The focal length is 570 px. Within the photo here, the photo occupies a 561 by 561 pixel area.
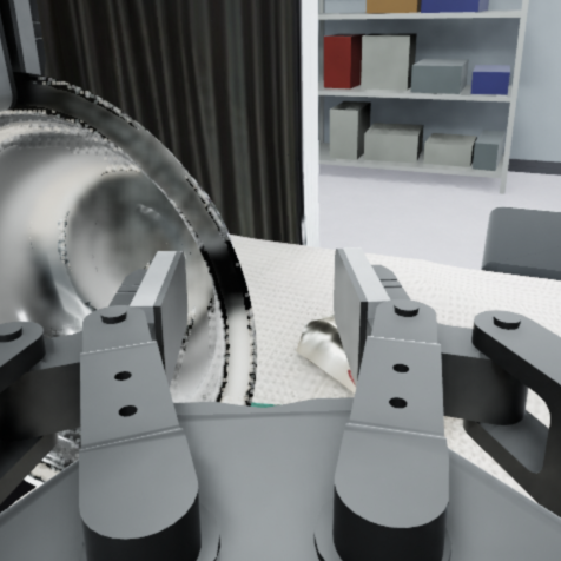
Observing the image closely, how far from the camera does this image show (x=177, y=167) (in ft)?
0.442

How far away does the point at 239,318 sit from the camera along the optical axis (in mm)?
145

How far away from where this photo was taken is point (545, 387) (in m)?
0.096

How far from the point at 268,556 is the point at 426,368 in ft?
0.121

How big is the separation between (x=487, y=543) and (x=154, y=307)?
0.078 meters

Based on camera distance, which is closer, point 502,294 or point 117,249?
point 117,249

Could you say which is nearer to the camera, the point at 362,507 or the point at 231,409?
the point at 362,507

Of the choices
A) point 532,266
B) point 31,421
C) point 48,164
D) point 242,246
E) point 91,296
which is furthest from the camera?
point 532,266

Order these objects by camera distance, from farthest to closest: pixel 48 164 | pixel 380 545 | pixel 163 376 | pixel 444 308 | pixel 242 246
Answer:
pixel 242 246 → pixel 444 308 → pixel 48 164 → pixel 163 376 → pixel 380 545

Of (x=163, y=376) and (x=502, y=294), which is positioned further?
(x=502, y=294)

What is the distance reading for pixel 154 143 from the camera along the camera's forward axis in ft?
0.441

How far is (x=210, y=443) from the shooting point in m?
0.082

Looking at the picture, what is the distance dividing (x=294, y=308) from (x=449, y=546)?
0.570m

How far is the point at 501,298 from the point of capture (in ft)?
2.097

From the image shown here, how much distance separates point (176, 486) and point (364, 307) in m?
0.070

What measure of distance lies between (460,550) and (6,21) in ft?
0.479

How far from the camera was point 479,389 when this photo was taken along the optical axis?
11.3 centimetres

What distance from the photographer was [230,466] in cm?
7.8

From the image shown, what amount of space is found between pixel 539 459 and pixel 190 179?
0.302 ft

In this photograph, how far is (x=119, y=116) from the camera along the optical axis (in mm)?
135

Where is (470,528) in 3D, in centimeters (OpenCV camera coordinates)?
(2.2, 2.8, 6.8)

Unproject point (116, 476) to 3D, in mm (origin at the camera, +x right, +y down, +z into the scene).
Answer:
(-18, 21, 64)

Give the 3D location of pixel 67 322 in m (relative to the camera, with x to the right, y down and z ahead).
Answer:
(-0.081, 0.015, 0.222)
